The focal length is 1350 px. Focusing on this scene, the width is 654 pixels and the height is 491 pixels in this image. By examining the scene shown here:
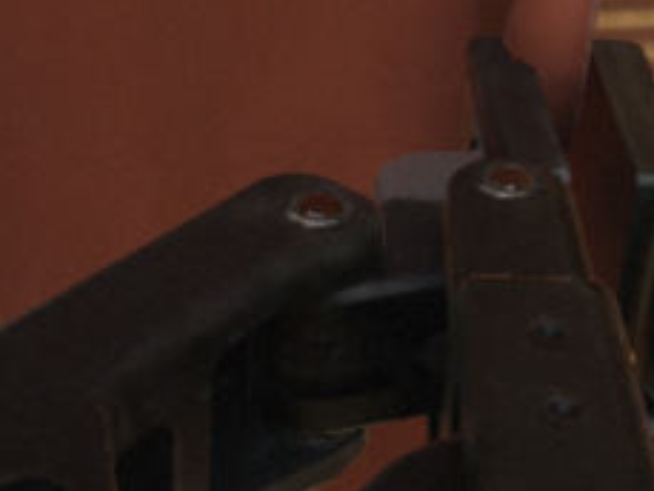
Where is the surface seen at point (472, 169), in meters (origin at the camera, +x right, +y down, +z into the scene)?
(0.014, -0.007, 0.127)

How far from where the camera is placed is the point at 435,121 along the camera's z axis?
0.19 meters

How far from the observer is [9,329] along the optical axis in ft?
0.34

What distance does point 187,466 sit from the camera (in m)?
0.11

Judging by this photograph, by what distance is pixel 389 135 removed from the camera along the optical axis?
0.19 metres

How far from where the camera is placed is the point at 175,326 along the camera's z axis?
104 millimetres

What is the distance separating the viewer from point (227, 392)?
12.7 centimetres

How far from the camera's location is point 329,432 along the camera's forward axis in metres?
0.13

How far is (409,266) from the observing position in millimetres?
124

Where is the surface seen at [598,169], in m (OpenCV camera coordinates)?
(0.031, -0.009, 0.154)

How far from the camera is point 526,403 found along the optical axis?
3.58 inches
